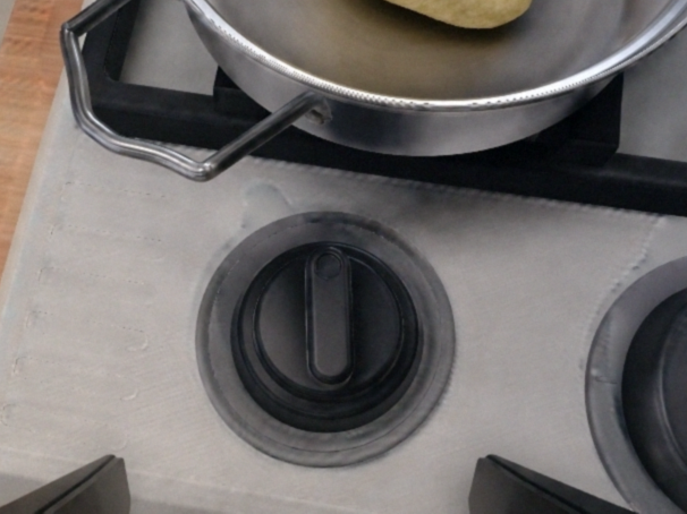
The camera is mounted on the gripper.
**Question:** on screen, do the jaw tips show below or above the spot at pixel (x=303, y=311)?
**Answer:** Below.

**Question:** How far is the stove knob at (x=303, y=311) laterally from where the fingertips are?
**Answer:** Right 0.001 meters.

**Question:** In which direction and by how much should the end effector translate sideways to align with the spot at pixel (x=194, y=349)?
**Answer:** Left 0.019 meters.

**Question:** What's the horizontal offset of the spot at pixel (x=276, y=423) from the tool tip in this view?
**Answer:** Left 0.004 meters.

